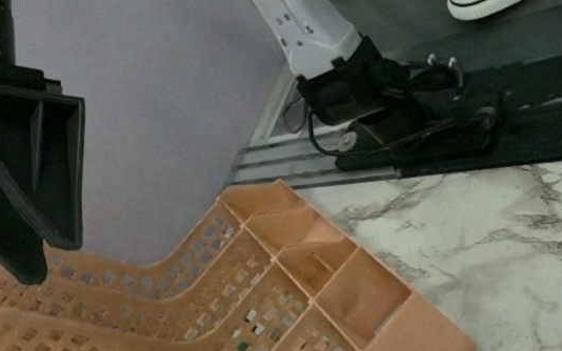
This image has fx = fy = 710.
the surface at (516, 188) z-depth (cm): 66
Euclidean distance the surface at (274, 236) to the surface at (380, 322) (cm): 17
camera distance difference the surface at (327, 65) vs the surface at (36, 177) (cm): 33
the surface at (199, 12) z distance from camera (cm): 101
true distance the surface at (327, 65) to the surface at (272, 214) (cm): 18
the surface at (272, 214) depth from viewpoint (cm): 76
